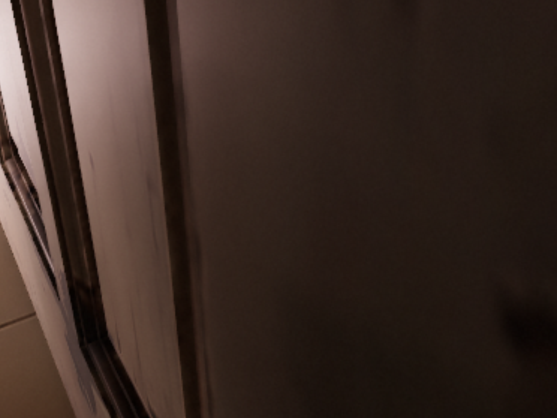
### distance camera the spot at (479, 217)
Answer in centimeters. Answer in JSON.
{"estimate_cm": 6.5}

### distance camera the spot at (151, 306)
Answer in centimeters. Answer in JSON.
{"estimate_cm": 22.9}

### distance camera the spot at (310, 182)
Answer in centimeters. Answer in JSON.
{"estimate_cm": 9.2}

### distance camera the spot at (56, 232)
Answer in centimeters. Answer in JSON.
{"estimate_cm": 33.7}

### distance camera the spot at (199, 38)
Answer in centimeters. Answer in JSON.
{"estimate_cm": 11.3}

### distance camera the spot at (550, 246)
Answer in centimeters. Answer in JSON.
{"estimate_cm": 5.9}

